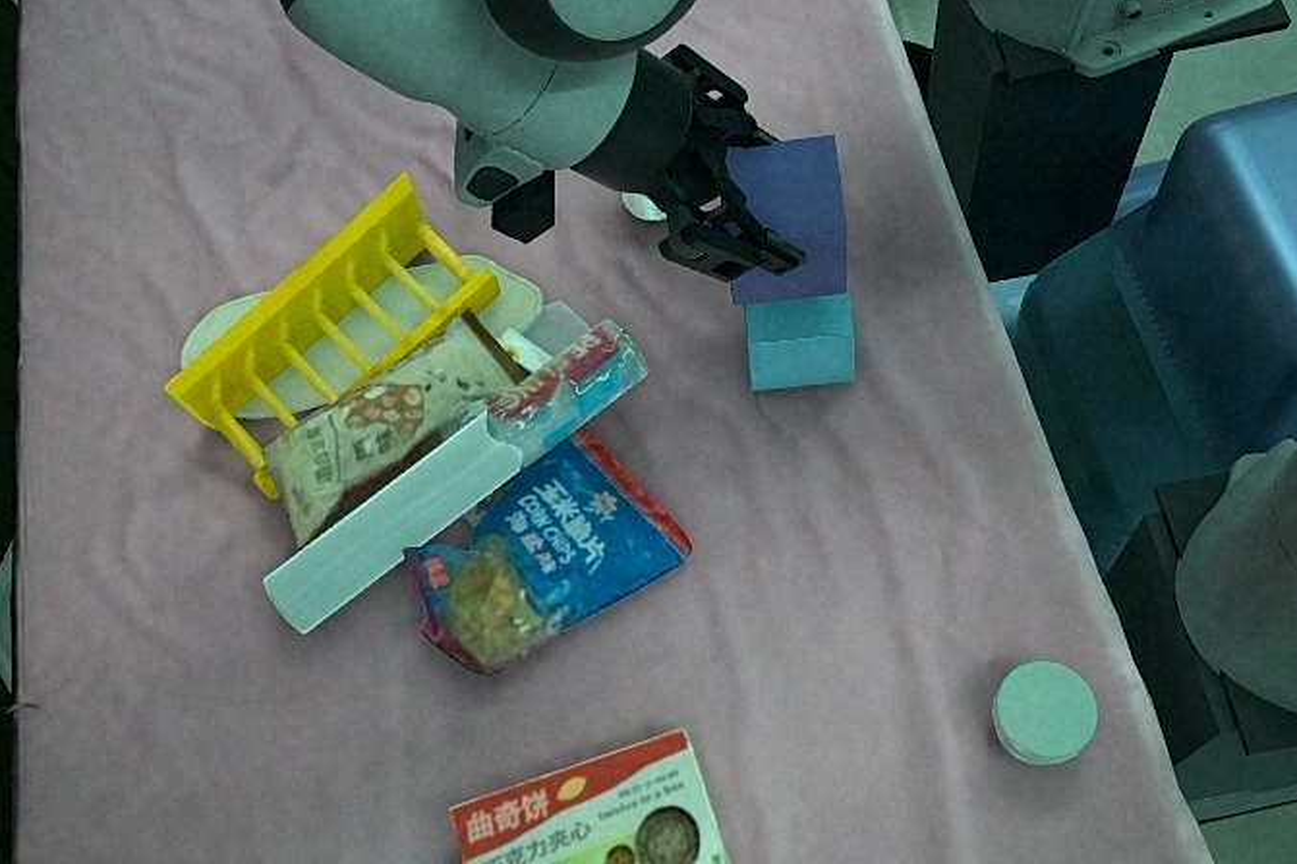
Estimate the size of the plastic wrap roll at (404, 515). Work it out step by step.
Physical span ≈ 28.8 cm
Opposite edges: (280, 610), (632, 342)
Apparent span = sqrt((632 - 280)^2 + (610 - 342)^2) = 442 px
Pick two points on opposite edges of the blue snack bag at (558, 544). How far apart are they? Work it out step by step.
Physical span ≈ 17.5 cm
Opposite edges: (425, 637), (641, 487)
Apparent span = sqrt((641 - 425)^2 + (637 - 487)^2) = 263 px
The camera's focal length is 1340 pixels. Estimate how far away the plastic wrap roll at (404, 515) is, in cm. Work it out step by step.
Distance = focal length * physical span / apparent span = 1340 * 28.8 / 442 = 87.3 cm
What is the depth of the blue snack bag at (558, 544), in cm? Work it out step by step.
Distance = focal length * physical span / apparent span = 1340 * 17.5 / 263 = 89.2 cm
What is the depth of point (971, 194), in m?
1.159
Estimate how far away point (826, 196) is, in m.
0.784
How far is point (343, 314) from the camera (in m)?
0.994
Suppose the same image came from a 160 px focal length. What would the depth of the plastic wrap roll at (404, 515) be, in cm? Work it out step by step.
Distance = focal length * physical span / apparent span = 160 * 28.8 / 442 = 10.4 cm
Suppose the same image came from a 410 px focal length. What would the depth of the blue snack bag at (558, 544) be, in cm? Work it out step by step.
Distance = focal length * physical span / apparent span = 410 * 17.5 / 263 = 27.3 cm
